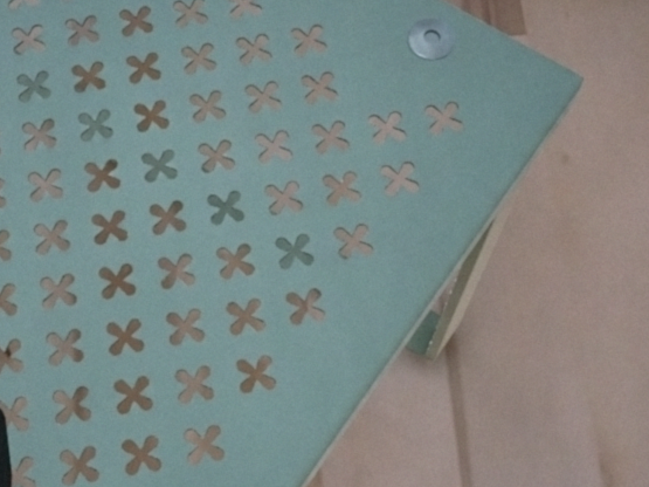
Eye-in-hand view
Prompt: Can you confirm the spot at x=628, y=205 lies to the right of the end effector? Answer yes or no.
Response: yes

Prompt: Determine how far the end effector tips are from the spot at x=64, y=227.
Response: Estimated at 27.5cm.

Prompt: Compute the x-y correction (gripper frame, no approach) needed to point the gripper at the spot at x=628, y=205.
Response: The alignment correction needed for the spot at x=628, y=205 in gripper coordinates is 10.9cm to the right and 5.0cm down.

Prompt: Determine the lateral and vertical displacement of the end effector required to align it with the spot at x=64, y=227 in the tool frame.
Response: The gripper should go 8.5cm to the left and 5.9cm down.

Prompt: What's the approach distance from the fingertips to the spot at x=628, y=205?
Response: Estimated 26.2cm.

